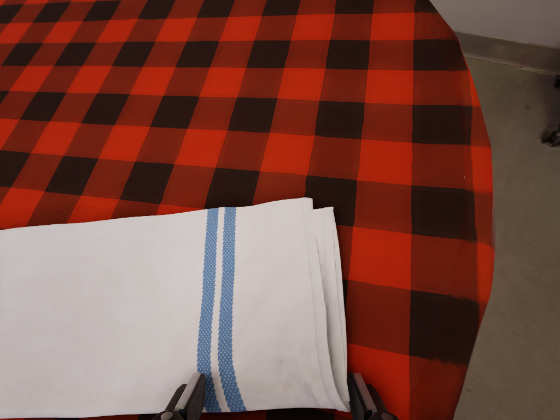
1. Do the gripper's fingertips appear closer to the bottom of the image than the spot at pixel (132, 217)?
Yes.
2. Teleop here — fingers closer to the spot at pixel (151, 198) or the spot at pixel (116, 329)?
It's the spot at pixel (116, 329) that's closer.
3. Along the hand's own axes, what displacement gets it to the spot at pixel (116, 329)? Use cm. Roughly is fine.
It's 11cm left, 2cm up and 2cm forward.
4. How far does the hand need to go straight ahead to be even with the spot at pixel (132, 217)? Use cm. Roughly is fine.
Approx. 5cm.
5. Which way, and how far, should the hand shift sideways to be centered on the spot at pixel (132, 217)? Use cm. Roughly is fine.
12cm left, roughly.
